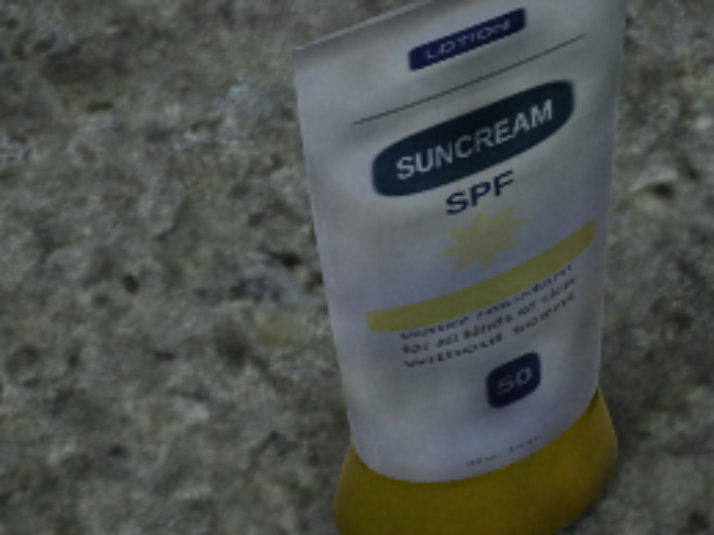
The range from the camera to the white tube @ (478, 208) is 83.6 cm.
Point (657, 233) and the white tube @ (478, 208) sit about 13.1 cm from each other.
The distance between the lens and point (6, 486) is 93.4 cm.
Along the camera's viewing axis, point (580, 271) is 87.0 cm out.
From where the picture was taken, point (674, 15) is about 98.7 cm away.
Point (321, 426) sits 94.0 cm from the camera.
